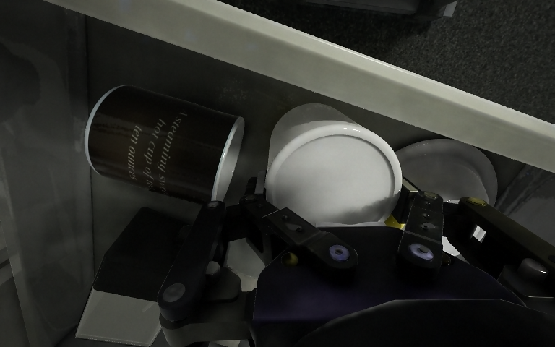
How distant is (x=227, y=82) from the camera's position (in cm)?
21.9

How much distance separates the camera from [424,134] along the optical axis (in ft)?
0.782

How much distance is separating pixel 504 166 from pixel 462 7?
85.4 cm

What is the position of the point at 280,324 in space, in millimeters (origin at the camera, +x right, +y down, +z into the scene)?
(1, 40, 58)

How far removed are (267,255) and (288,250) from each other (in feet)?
0.082

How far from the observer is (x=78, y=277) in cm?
30.8

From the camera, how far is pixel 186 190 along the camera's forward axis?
0.567ft

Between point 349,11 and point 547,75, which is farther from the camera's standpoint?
point 547,75

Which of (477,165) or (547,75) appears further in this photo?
(547,75)

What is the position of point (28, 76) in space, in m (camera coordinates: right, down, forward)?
(-0.204, -0.079, 0.180)

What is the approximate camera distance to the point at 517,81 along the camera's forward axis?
85.6 cm

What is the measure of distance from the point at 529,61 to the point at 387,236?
1.255 metres

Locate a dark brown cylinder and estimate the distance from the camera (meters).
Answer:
(125, 142), 0.158 meters

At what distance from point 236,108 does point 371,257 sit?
0.197 meters

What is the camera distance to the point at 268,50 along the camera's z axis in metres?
0.091

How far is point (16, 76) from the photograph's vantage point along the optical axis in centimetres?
17.3

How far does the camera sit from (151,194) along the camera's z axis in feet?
0.892

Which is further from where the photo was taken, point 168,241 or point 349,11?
point 349,11
